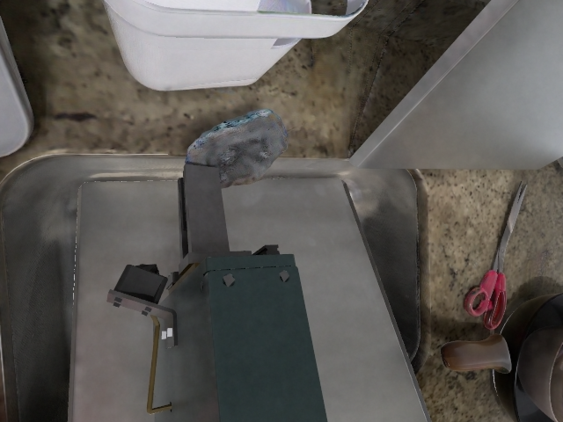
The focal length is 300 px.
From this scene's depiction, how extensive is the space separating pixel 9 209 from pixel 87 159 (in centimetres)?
7.3

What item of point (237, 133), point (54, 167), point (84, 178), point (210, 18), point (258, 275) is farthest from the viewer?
point (84, 178)

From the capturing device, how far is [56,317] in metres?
0.338

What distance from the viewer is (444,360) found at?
1.095 feet

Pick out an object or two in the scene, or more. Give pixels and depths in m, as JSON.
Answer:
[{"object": "grey scrubber", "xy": [232, 150], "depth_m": 0.233}, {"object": "pink scissors", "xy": [487, 289], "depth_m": 0.443}, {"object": "beige bowl", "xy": [534, 371], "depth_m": 0.438}]

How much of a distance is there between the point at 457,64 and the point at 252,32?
0.157 meters

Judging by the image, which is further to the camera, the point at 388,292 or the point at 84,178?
the point at 388,292

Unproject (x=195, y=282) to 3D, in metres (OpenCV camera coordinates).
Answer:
(-0.039, 0.032, 0.137)

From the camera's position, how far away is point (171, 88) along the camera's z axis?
267 mm

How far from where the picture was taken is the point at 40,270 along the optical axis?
0.308 m

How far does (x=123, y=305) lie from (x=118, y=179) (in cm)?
24.2

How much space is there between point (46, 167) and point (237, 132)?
182 mm

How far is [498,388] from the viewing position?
1.487 feet

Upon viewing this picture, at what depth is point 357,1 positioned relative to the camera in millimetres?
205

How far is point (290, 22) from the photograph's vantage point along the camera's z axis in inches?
7.14

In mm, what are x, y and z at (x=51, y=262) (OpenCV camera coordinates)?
(-252, 56, 333)

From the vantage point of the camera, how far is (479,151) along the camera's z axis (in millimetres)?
380

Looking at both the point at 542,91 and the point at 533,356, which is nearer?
the point at 542,91
